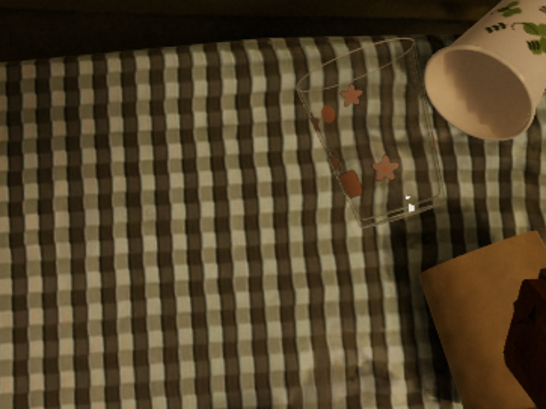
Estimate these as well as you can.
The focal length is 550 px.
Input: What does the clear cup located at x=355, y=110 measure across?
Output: It measures about 0.063 meters.
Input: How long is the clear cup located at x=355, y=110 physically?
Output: I'd guess 0.098 meters.
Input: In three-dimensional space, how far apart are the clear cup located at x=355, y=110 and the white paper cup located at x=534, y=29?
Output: Just about 0.119 meters.
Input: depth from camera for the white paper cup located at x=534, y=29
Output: Estimated at 0.323 meters.
